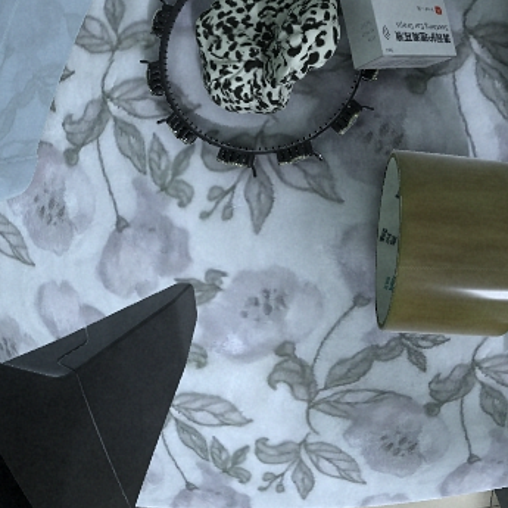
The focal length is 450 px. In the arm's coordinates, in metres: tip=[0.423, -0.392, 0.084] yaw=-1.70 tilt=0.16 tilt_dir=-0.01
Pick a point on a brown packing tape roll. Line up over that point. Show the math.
Brown packing tape roll: pixel (457, 209)
Spot straight below the gripper: (350, 214)
Gap right in the picture ≈ 0.038 m
Gap up in the picture ≈ 0.015 m
Picture right, in the arm's axes = (cos(yaw), sin(yaw)) = (cos(-1.70), sin(-1.70)) = (-0.129, -0.992)
Picture up, in the arm's axes = (-sin(yaw), cos(yaw)) = (0.992, -0.129)
Move = gap right × picture right + gap up × picture up = 0.038 × (-0.129, -0.992) + 0.015 × (0.992, -0.129) = (0.010, -0.040) m
New position = tip + move = (0.423, -0.392) + (0.010, -0.040) = (0.433, -0.432) m
Length of the move = √(0.010² + (-0.040)²) = 0.041 m
Lined up before moving (within 0.02 m)? 0.041 ≥ 0.02, so no
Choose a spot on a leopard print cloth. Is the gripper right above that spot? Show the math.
Leopard print cloth: pixel (234, 33)
Spot straight below the gripper: (350, 214)
Gap right in the picture ≈ -0.058 m
Gap up in the picture ≈ 0.095 m
Picture right, in the arm's axes = (cos(yaw), sin(yaw)) = (cos(-1.70), sin(-1.70)) = (-0.129, -0.992)
Picture up, in the arm's axes = (-sin(yaw), cos(yaw)) = (0.992, -0.129)
Move = gap right × picture right + gap up × picture up = -0.058 × (-0.129, -0.992) + 0.095 × (0.992, -0.129) = (0.102, 0.045) m
New position = tip + move = (0.423, -0.392) + (0.102, 0.045) = (0.525, -0.347) m
Length of the move = √(0.102² + 0.045²) = 0.111 m
Lined up (within 0.02 m)? 0.111 ≥ 0.02, so no
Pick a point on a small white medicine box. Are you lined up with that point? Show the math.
Small white medicine box: pixel (390, 2)
Spot straight below the gripper: (350, 214)
Gap right in the picture ≈ 0.016 m
Gap up in the picture ≈ 0.106 m
Picture right, in the arm's axes = (cos(yaw), sin(yaw)) = (cos(-1.70), sin(-1.70)) = (-0.129, -0.992)
Picture up, in the arm's axes = (-sin(yaw), cos(yaw)) = (0.992, -0.129)
Move = gap right × picture right + gap up × picture up = 0.016 × (-0.129, -0.992) + 0.106 × (0.992, -0.129) = (0.103, -0.030) m
New position = tip + move = (0.423, -0.392) + (0.103, -0.030) = (0.526, -0.422) m
Length of the move = √(0.103² + (-0.030)²) = 0.107 m
Lined up (within 0.02 m)? 0.107 ≥ 0.02, so no
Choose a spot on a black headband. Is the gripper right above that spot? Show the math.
Black headband: pixel (158, 27)
Spot straight below the gripper: (350, 214)
Gap right in the picture ≈ -0.103 m
Gap up in the picture ≈ 0.106 m
Picture right, in the arm's axes = (cos(yaw), sin(yaw)) = (cos(-1.70), sin(-1.70)) = (-0.129, -0.992)
Picture up, in the arm's axes = (-sin(yaw), cos(yaw)) = (0.992, -0.129)
Move = gap right × picture right + gap up × picture up = -0.103 × (-0.129, -0.992) + 0.106 × (0.992, -0.129) = (0.118, 0.089) m
New position = tip + move = (0.423, -0.392) + (0.118, 0.089) = (0.541, -0.303) m
Length of the move = √(0.118² + 0.089²) = 0.148 m
Lined up (within 0.02 m)? 0.148 ≥ 0.02, so no
